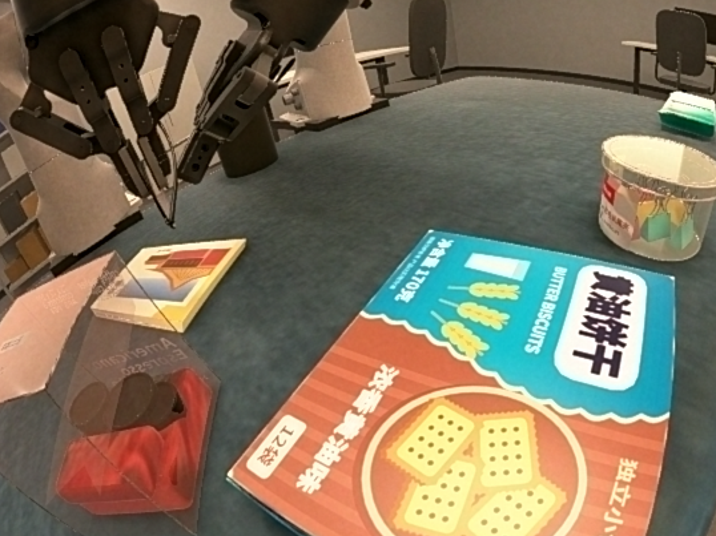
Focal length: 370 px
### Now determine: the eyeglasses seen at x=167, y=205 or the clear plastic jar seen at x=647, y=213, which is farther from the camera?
The eyeglasses.

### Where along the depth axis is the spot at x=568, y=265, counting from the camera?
15.8 cm.

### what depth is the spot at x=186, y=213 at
46.0 cm.

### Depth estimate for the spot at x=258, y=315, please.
25.0 cm.

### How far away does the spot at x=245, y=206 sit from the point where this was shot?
41.9 cm.

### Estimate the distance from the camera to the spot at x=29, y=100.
14.1 cm.

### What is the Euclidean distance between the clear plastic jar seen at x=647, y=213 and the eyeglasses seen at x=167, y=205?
32.9 cm.

